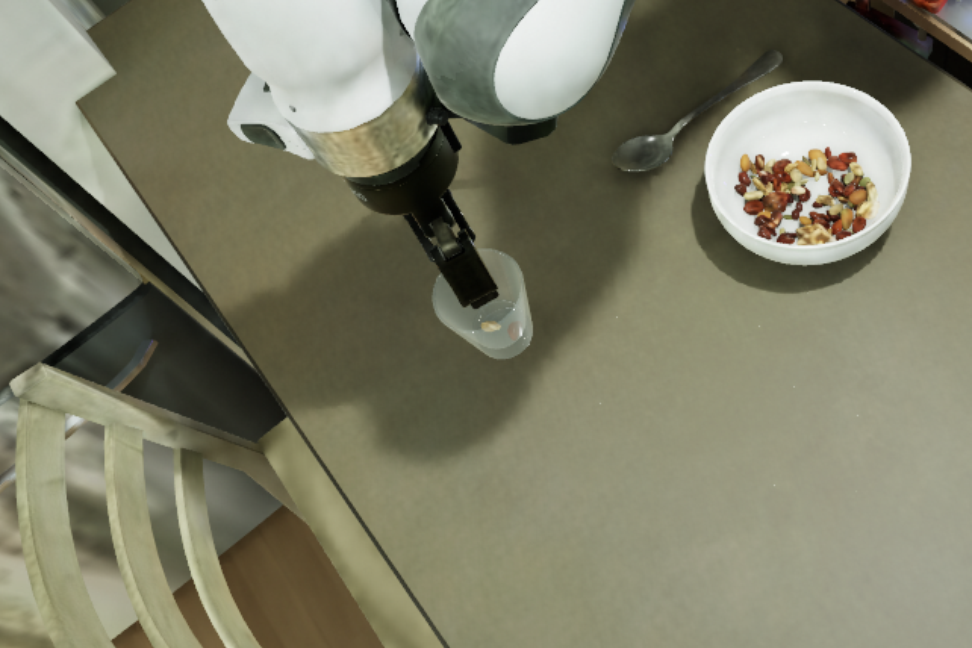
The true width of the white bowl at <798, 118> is sixteen centimetres.
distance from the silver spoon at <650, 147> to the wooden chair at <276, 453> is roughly sixty-one centimetres
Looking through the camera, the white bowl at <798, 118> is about ninety centimetres away.
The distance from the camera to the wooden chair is one hundred twenty-four centimetres.
